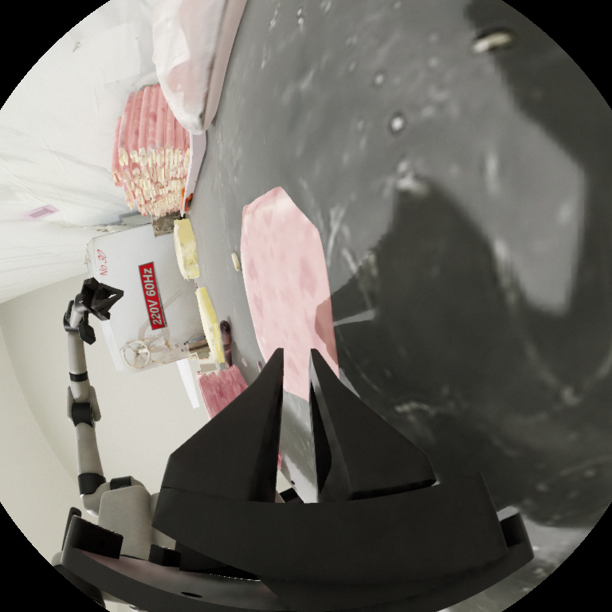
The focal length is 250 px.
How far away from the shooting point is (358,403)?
0.067 meters

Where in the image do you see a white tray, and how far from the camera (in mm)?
(200,146), 260 mm

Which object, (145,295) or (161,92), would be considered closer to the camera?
(161,92)

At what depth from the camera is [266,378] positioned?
80 mm

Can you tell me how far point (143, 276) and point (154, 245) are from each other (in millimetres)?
127

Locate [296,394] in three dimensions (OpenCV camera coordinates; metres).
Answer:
(-0.008, 0.068, 0.183)

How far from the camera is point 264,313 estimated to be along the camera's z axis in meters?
0.185

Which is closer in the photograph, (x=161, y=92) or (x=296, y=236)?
(x=296, y=236)

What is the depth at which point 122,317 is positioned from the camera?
0.778m

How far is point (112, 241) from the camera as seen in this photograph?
2.393 ft

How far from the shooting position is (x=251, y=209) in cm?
16.5

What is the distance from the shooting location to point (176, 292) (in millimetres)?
884

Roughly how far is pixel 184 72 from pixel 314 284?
9.50 inches

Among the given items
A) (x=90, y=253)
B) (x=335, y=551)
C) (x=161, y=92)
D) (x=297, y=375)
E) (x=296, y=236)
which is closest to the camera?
(x=335, y=551)

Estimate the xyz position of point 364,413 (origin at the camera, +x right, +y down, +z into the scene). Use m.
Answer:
(0.016, 0.029, 0.062)

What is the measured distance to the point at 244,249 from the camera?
0.188m

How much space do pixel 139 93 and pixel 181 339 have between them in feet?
2.815
